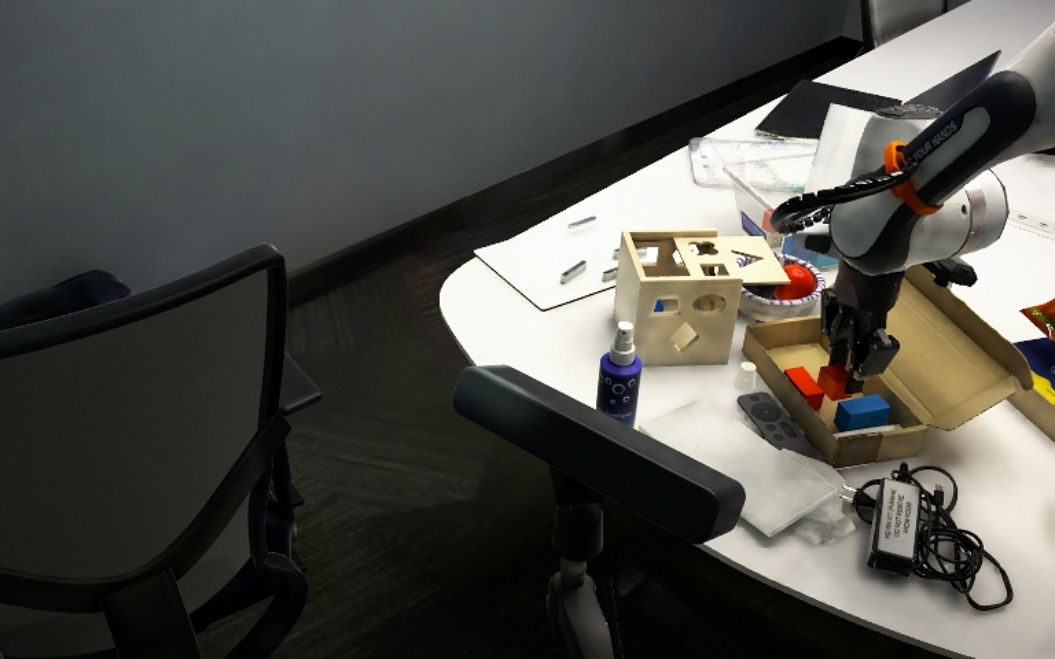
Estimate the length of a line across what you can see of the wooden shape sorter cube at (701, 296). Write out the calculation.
Physical size ≈ 19.7 cm
Edge pixels: (701, 227), (701, 364)
Size in pixels = 364 - 227 = 137 px
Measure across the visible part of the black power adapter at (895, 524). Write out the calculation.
Physical size ≈ 4.9 cm
Edge pixels: (872, 521), (918, 527)
Size in pixels = sqrt((918 - 872)^2 + (527 - 521)^2) = 46 px
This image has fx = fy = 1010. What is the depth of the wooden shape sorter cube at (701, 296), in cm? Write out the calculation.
Depth = focal length * physical size / size in pixels = 1010 * 19.7 / 137 = 145.2 cm
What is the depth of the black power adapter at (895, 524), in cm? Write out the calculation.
Depth = focal length * physical size / size in pixels = 1010 * 4.9 / 46 = 107.6 cm
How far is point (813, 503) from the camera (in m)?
1.16
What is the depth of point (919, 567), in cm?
108.9
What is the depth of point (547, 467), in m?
2.38
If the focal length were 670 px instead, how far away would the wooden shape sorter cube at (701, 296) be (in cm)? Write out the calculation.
Depth = focal length * physical size / size in pixels = 670 * 19.7 / 137 = 96.3 cm
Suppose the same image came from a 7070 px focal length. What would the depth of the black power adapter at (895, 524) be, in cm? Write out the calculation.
Depth = focal length * physical size / size in pixels = 7070 * 4.9 / 46 = 753.1 cm
